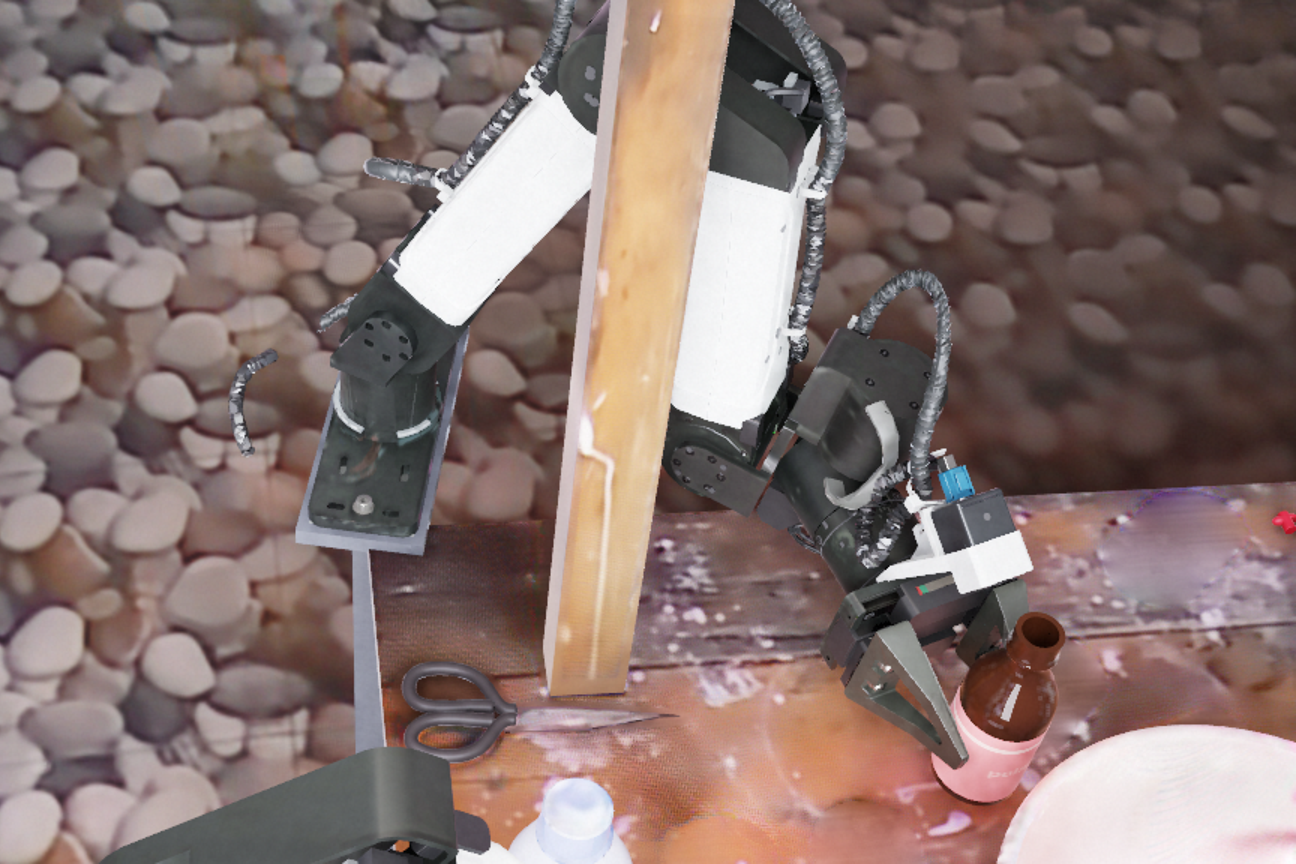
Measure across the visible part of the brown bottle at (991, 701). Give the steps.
Real size ≈ 4.8 cm
Opposite edges: (960, 685), (1046, 729)
Apparent size = √((1046 - 960)² + (729 - 685)²) = 97 px
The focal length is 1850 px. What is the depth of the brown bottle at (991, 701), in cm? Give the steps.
Depth = focal length · real size / apparent size = 1850 · 4.8 / 97 = 91.5 cm
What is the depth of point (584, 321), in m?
0.89
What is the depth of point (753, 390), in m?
1.02
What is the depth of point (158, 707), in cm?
191.6
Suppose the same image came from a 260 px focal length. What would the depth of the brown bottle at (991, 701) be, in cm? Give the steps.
Depth = focal length · real size / apparent size = 260 · 4.8 / 97 = 12.9 cm
